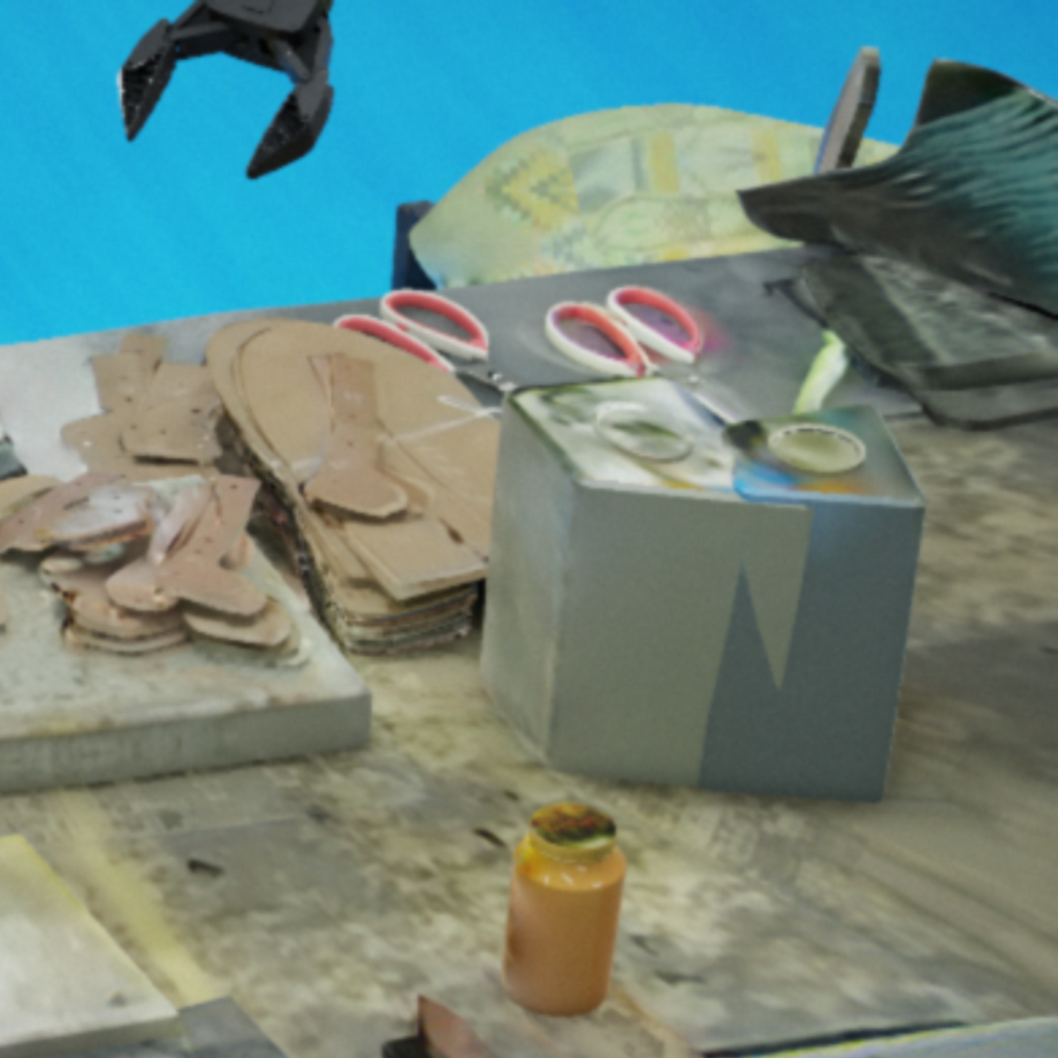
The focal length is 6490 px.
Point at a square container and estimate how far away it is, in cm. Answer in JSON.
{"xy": [839, 622], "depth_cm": 421.2}
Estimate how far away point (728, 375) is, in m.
4.776
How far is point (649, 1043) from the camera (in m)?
4.019
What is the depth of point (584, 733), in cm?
427.1
